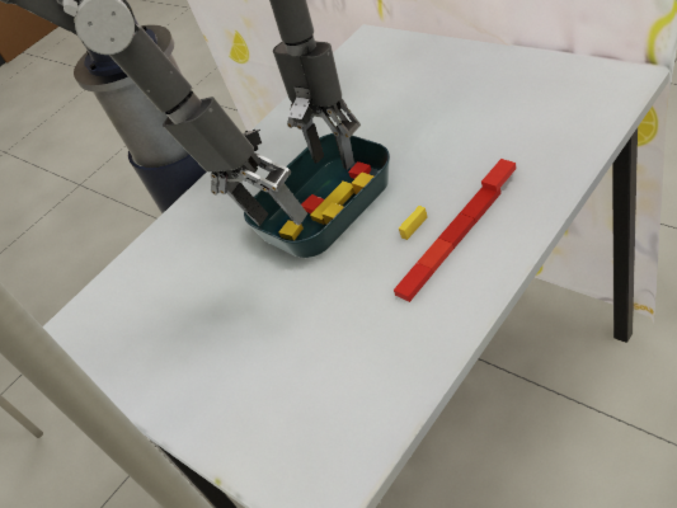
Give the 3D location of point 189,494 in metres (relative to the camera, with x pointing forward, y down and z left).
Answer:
(0.471, 0.157, 0.097)

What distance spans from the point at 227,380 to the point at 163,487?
1.893ft

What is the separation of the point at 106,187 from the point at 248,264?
5.952ft

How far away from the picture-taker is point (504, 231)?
1067 mm

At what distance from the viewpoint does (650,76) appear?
1.214 meters

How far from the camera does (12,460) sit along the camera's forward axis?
6.571ft

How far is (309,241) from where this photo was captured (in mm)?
1099

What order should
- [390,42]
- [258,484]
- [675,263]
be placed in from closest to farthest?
[258,484] < [390,42] < [675,263]

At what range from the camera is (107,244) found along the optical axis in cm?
255.0

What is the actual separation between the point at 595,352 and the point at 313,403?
1.013 meters

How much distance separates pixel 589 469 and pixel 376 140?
2.803 feet

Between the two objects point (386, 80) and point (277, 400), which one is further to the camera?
point (386, 80)

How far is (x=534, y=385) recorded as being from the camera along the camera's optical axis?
171.3 cm

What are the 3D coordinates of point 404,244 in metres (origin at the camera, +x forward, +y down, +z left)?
(1.107, -0.015, -0.102)

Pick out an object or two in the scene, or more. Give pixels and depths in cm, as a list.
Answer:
- yellow block [407,225]: 110.1 cm
- red block [419,276]: 103.6 cm

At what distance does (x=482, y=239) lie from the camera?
1070mm

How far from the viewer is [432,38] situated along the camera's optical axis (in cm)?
148.5

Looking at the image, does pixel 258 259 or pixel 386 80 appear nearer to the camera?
pixel 258 259
